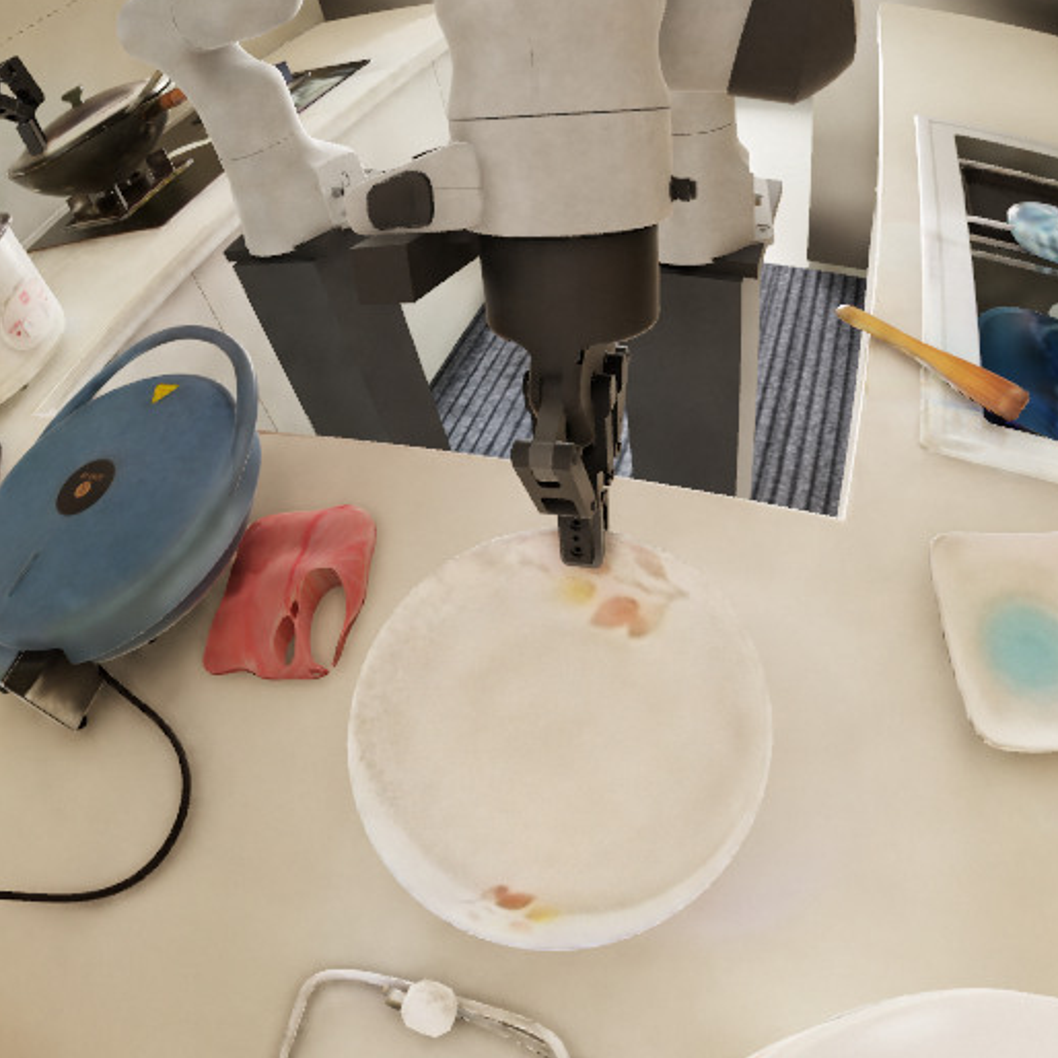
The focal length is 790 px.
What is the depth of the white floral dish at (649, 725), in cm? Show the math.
Actual span ≈ 21.0 cm
Edges: (347, 738), (771, 738)
Apparent span = 771 − 347 = 424 px
Distance = focal length × actual span / apparent span = 790 × 21.0 / 424 = 39.1 cm
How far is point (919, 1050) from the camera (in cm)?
19.0
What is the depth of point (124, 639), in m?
0.53
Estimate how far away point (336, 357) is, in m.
1.03
